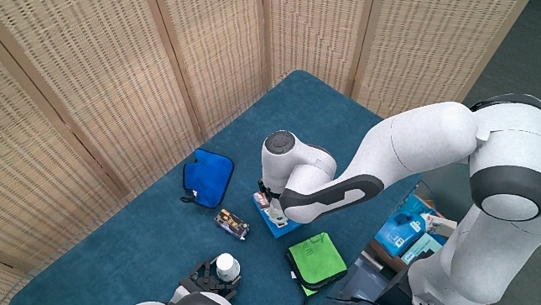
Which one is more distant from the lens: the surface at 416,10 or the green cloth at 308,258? the surface at 416,10
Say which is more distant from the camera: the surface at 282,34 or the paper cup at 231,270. the surface at 282,34
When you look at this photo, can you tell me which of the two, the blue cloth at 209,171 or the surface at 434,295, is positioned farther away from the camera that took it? the blue cloth at 209,171
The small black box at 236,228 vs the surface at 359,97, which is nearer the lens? the small black box at 236,228
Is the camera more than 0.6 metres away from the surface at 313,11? yes
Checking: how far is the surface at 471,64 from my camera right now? 1.58 metres
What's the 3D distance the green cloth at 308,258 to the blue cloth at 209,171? 0.46 metres
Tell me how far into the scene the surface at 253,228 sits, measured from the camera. 1.16 metres
